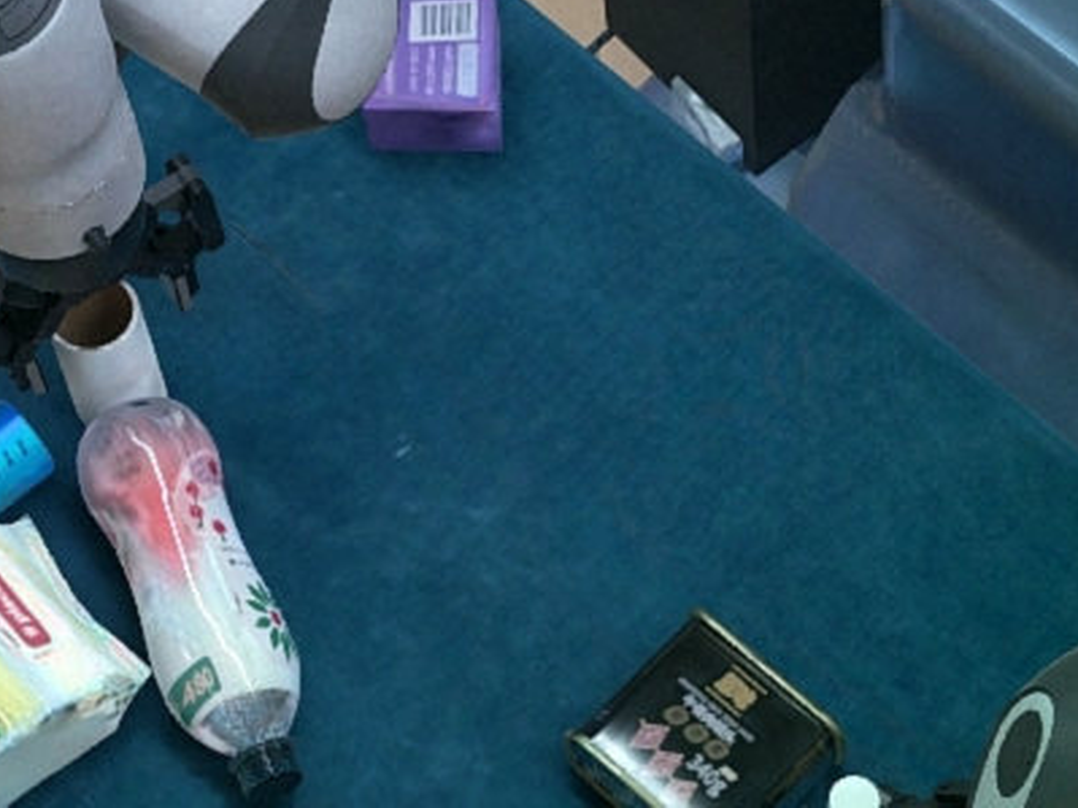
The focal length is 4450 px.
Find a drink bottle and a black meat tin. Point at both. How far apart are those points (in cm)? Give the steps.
Drink bottle: at (160, 522), depth: about 215.4 cm
Black meat tin: at (706, 730), depth: about 208.6 cm
Offset in the image plane: about 27.4 cm
Depth offset = 215.4 - 208.6 = 6.8 cm
Straight-line distance = sqrt(offset in the image plane^2 + depth offset^2) = sqrt(27.4^2 + 6.8^2) = 28.2 cm
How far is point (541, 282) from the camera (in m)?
2.26
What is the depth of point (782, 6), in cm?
249.9
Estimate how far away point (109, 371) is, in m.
2.18
